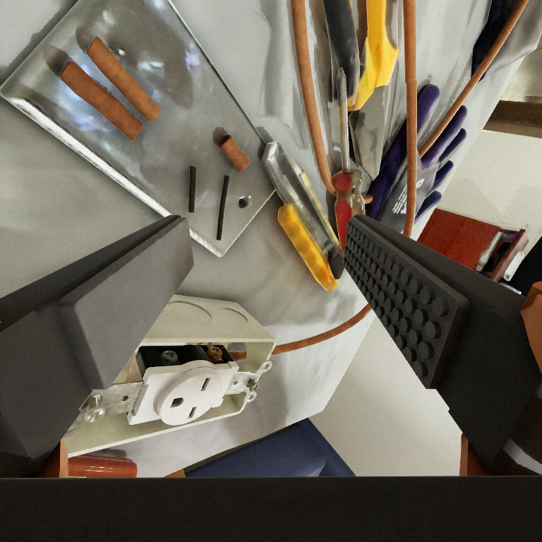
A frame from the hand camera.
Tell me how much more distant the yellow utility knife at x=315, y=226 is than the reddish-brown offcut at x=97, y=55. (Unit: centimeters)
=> 10.4 cm.
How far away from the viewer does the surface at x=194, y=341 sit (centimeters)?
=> 12.2 cm.
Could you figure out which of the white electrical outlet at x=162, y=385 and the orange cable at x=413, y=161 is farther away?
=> The orange cable.
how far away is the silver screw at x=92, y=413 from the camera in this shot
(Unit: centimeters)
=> 9.7 cm.
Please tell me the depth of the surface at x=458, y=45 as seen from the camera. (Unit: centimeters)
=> 22.0 cm.
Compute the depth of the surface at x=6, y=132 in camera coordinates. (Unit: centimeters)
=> 9.3 cm.
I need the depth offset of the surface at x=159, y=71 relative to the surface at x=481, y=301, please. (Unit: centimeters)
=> 6.6 cm.
